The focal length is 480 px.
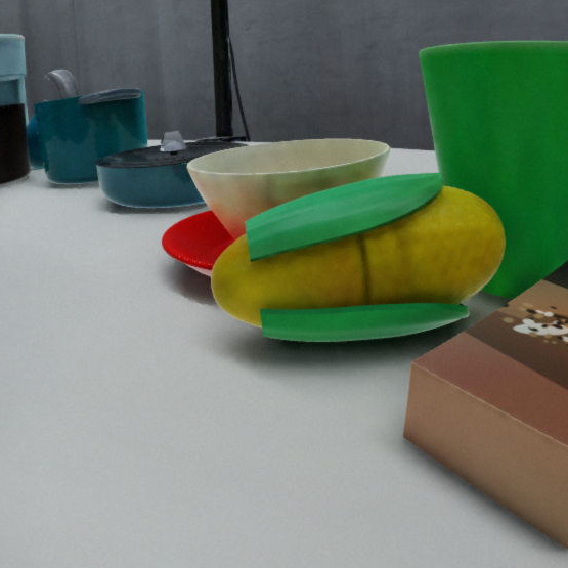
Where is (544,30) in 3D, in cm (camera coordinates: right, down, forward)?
(37.8, -32.1, 52.9)

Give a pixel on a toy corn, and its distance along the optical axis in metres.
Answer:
[401, 268], 0.116 metres

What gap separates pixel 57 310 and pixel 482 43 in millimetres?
163

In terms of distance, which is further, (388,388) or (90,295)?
(90,295)

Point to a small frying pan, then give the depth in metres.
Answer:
(131, 193), 0.285 metres

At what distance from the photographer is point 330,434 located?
0.10m

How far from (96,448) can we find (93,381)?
0.03 meters

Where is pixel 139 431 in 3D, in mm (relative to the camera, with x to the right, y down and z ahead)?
(-31, 34, 100)

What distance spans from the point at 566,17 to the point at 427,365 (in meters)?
0.65

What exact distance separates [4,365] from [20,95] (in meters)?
0.75

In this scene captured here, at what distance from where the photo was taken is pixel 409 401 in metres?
0.09

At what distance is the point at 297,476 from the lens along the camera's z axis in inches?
3.48

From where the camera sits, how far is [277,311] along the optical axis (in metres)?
0.12

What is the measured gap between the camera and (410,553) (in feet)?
0.23

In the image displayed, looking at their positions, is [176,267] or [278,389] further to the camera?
[176,267]

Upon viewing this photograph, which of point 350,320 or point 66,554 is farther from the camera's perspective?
point 350,320

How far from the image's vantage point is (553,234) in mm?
133

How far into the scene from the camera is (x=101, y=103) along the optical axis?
37.3 centimetres

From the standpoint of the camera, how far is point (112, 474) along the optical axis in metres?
0.09
